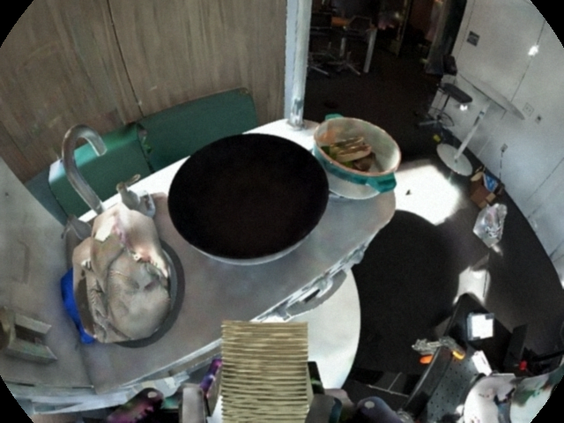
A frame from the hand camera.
the depth at the spot at (45, 300) in millimetres?
=> The camera sees the spot at (45, 300) at a depth of 159 millimetres.
Guess how far the spot at (163, 178) is from the lens. Measure in millimetres.
=> Looking through the camera, the spot at (163, 178) is about 352 millimetres away.
I'd like the distance from the camera to the clear box at (480, 325). Measure in millimetres.
=> Along the camera's viewing axis, the clear box at (480, 325) is 399 millimetres out.
please estimate depth for the black bowl at (226, 218)
Measure in millimetres.
=> By my estimate, the black bowl at (226, 218) is 275 millimetres from the camera.
Is the gap between the camera and the beige oval ring at (342, 156) smaller than 400 millimetres? (Y/N)
=> Y.
depth from camera for the spot at (229, 276)
Measure in millimetres.
=> By my estimate, the spot at (229, 276) is 262 millimetres from the camera.
How much distance separates the camera from the spot at (164, 230) in millimetres?
=> The spot at (164, 230) has a depth from the camera of 295 millimetres.
depth of the spot at (220, 142)
Measure in millimetres.
=> The estimated depth of the spot at (220, 142) from the camera is 270 millimetres.
